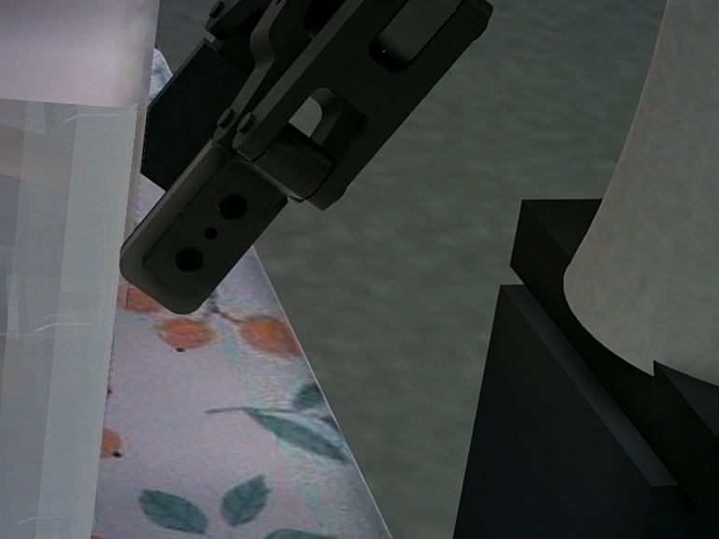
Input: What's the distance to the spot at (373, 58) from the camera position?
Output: 528 millimetres
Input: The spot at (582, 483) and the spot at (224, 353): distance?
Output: 132 millimetres
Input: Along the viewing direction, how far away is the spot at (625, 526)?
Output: 828 millimetres
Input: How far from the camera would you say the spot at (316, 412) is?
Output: 817 millimetres
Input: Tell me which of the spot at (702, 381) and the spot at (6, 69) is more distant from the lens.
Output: the spot at (702, 381)
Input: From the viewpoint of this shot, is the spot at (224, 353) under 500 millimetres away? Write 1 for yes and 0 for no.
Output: 0
